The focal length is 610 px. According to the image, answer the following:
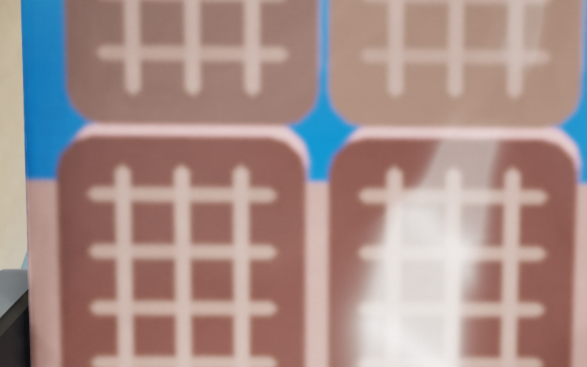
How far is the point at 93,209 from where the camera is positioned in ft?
0.186

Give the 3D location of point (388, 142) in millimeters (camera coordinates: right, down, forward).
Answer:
(9, -4, 55)

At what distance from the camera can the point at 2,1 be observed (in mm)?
178

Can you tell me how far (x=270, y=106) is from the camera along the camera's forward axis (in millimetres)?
55

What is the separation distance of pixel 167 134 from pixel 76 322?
20mm

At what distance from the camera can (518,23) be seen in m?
0.054

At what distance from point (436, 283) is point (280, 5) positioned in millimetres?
29

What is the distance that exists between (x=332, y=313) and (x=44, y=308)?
27mm

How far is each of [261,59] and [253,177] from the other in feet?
0.035

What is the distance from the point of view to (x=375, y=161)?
0.056 metres

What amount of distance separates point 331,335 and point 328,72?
2.4 centimetres

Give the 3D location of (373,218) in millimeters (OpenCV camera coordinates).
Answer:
(7, 3, 56)

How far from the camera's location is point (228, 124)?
0.182 feet

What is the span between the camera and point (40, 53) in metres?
0.055

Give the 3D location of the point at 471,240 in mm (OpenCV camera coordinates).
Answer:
(16, 5, 56)

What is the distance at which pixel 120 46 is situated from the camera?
5.5 cm

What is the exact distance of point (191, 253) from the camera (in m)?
0.057
